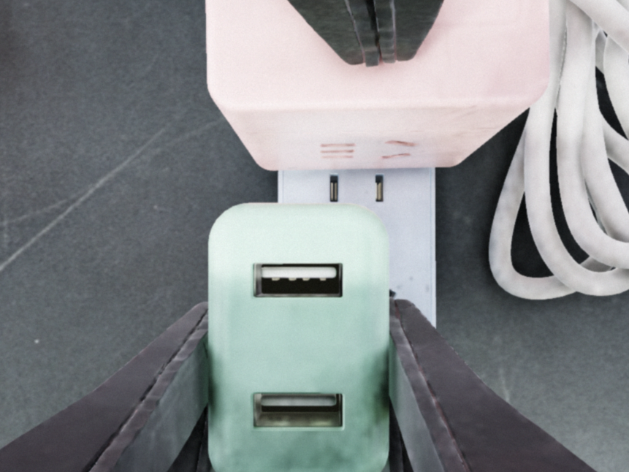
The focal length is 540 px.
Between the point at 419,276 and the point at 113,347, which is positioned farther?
the point at 113,347

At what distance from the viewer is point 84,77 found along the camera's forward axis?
187 mm

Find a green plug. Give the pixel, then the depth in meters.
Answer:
(291,411), 0.083 meters

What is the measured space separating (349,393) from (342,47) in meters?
0.050

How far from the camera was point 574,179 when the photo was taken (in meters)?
0.150

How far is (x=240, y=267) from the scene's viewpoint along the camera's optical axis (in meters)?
0.076

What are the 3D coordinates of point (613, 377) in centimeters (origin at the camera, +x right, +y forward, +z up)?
(9.7, 17.3, -4.6)

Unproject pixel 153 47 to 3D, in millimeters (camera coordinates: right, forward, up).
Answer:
(-54, 187, 63)

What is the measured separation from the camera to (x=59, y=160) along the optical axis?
0.185 meters

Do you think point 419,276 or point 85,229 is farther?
point 85,229

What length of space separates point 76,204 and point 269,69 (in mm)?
115

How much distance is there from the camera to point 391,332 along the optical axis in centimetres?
8.0

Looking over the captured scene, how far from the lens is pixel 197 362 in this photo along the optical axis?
76 millimetres

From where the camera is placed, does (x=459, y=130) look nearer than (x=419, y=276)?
Yes

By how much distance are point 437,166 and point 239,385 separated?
96 mm

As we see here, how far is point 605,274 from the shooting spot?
5.88 inches

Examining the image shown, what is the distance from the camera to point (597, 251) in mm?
137

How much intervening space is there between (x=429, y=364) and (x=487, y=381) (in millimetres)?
117
